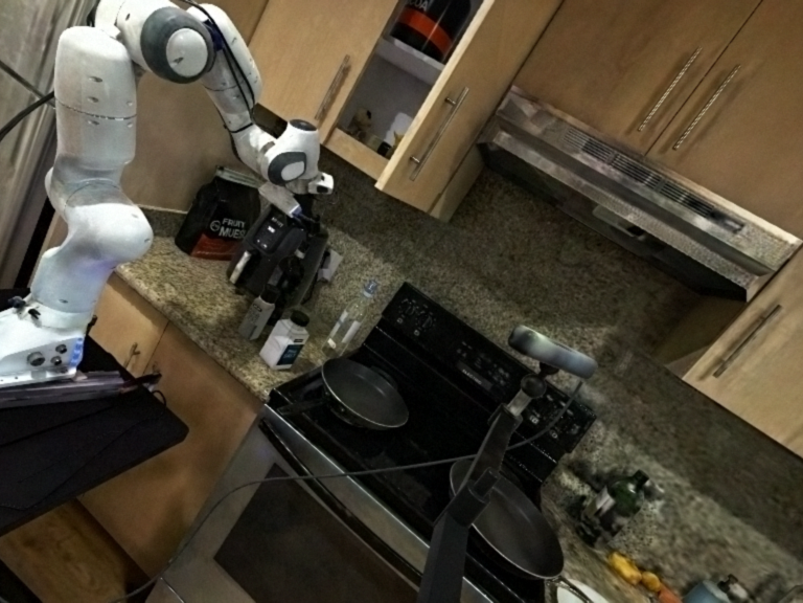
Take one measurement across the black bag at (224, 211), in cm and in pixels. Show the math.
True size ≈ 35.3 cm
Edge pixels: (201, 258), (243, 173)
Size in pixels = √((243 − 201)² + (258 − 173)²) = 95 px
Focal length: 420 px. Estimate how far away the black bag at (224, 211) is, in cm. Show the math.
Depth = focal length × true size / size in pixels = 420 × 35.3 / 95 = 156.1 cm
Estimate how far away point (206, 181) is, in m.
1.59
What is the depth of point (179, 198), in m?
1.53
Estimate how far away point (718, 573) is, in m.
1.32
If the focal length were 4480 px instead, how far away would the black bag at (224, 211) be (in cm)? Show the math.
Depth = focal length × true size / size in pixels = 4480 × 35.3 / 95 = 1664.7 cm
